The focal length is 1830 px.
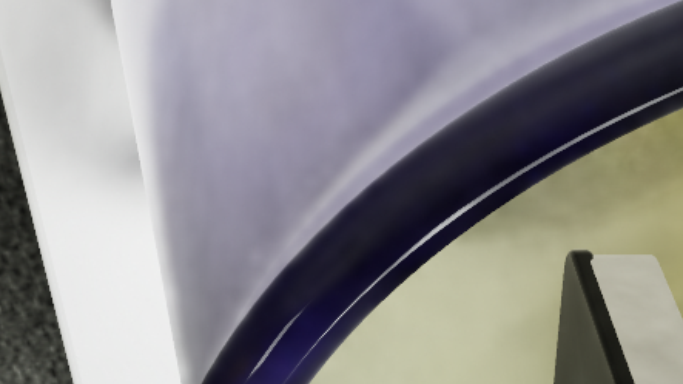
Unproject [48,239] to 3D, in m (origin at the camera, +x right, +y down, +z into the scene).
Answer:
(-0.033, 0.005, 0.205)

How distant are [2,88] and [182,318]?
66 millimetres

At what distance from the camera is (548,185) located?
209mm

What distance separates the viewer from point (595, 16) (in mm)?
107

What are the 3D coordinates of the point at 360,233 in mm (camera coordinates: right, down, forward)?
(1, 2, 102)

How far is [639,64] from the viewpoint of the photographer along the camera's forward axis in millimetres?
98

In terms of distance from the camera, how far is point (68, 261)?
0.208 metres

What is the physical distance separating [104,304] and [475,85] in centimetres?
11.3

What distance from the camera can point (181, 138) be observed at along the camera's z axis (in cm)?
13.8

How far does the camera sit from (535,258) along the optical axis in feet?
0.675

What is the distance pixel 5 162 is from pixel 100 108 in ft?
3.087

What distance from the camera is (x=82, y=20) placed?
18.8 cm

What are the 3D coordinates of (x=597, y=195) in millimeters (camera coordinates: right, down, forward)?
(29, 0, 210)

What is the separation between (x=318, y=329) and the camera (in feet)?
0.341

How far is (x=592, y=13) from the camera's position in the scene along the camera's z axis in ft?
0.353

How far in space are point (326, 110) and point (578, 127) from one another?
0.079ft
